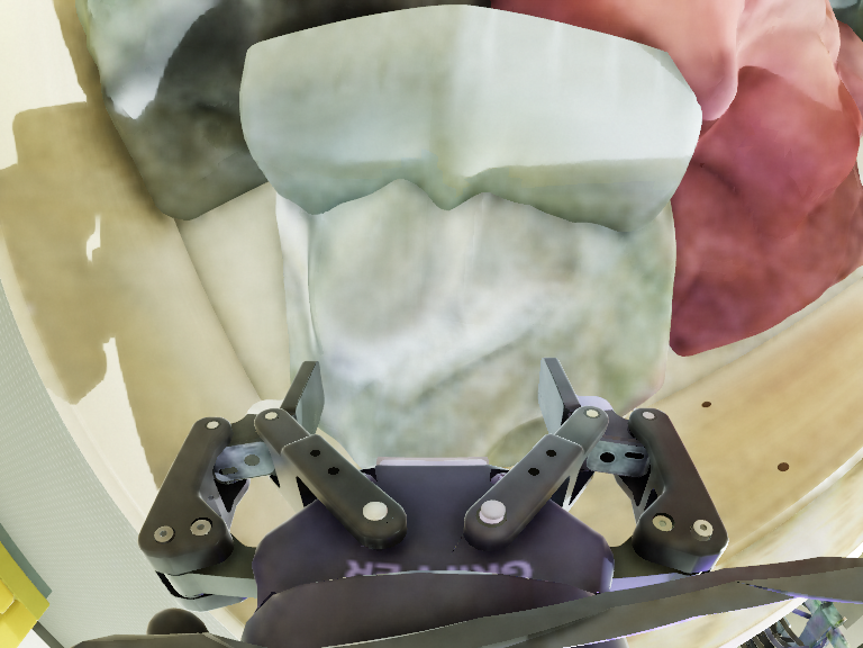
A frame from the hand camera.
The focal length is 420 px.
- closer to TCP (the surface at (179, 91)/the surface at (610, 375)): The surface at (610, 375).
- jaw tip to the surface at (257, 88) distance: 5.5 inches.
